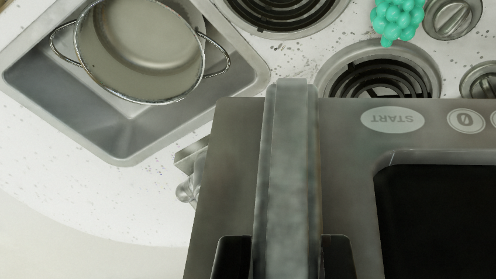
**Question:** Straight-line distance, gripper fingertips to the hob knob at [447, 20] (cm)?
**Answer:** approximately 38.2cm

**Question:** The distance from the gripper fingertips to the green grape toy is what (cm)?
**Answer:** approximately 33.6cm

